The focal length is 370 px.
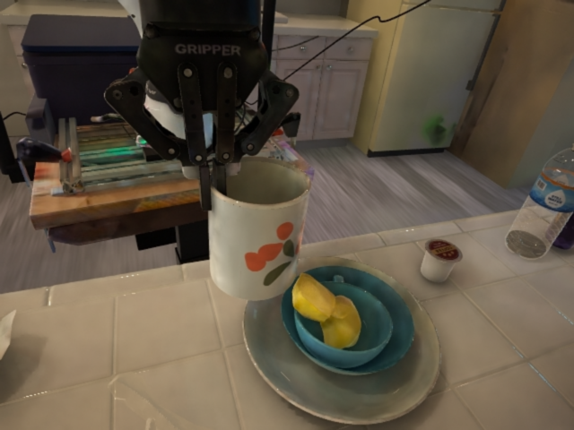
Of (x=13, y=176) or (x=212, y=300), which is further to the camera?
(x=13, y=176)

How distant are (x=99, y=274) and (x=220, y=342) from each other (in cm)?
150.8

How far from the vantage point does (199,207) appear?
0.817 m

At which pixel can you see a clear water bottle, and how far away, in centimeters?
(550, 213), 53.0 centimeters

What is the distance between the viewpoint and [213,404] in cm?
35.5

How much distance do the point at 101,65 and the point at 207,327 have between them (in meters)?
0.755

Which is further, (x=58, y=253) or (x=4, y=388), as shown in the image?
(x=58, y=253)

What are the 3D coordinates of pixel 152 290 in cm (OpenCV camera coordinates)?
(-17.0, 9.6, 46.4)

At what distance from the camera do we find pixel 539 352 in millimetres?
440

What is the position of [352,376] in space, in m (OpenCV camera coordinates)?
(0.069, 0.170, 0.385)

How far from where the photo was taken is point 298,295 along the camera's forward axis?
0.370m

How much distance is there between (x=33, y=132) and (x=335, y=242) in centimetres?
68.0

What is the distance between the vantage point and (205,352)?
0.400 m

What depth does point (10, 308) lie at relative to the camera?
0.423 metres

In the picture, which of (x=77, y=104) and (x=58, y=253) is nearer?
(x=77, y=104)

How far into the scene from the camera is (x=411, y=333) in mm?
386

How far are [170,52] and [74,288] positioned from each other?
0.352 metres

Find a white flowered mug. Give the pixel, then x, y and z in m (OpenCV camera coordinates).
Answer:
(256,264), at (-0.024, 0.040, 0.292)

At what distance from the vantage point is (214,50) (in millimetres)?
235

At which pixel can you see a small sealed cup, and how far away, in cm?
(445,255), 50.0 cm
